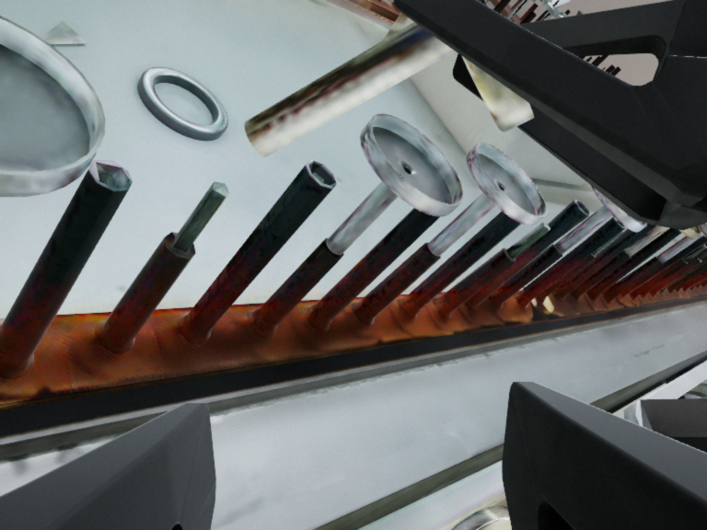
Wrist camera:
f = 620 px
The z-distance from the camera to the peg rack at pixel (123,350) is 0.334m.
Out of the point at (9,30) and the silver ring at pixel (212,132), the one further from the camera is the silver ring at pixel (212,132).
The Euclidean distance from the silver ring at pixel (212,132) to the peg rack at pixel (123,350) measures 0.281m.
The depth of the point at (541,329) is 0.707m.
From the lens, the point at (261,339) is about 0.407m away.
